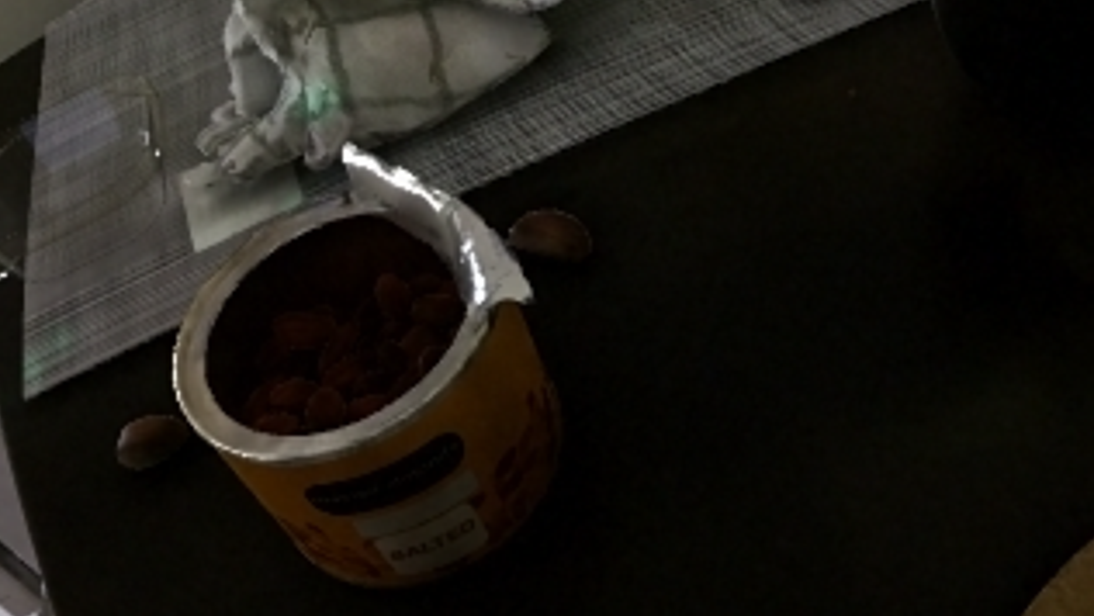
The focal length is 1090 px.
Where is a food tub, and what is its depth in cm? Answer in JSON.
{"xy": [451, 437], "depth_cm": 23.9}
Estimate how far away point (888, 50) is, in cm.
36.9
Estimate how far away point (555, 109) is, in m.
0.384
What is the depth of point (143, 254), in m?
0.387
